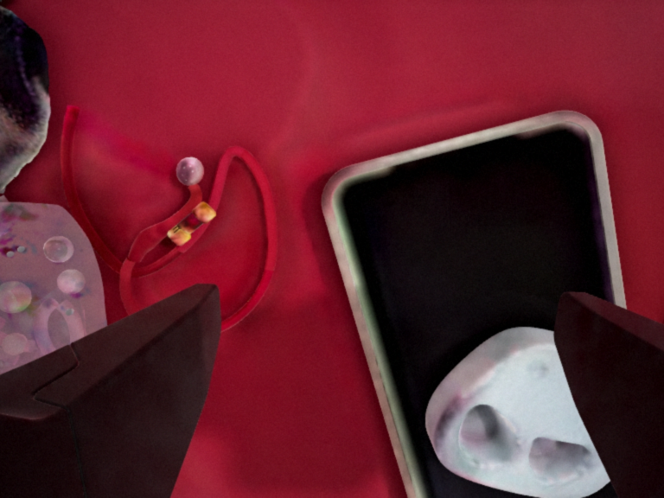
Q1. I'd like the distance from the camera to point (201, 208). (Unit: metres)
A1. About 0.165 metres

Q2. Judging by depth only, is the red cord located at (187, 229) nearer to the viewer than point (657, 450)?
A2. No

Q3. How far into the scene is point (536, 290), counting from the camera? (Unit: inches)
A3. About 6.7 inches

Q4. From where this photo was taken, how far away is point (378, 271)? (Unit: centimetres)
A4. About 17.0 centimetres

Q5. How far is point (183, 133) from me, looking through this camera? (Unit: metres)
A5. About 0.171 metres

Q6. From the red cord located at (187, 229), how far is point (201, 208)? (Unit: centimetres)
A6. About 0.8 centimetres

